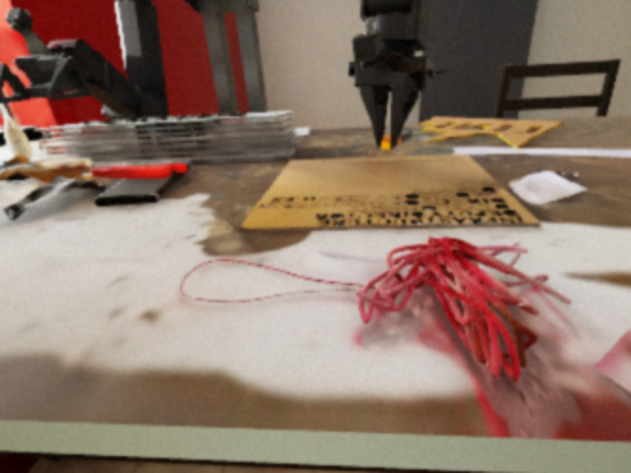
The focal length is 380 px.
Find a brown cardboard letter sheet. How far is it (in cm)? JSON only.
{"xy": [352, 186], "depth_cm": 48.6}
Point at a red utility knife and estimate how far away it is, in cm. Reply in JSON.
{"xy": [175, 169], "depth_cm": 55.2}
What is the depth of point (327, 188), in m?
0.485
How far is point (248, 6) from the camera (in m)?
1.024
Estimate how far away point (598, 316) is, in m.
0.238
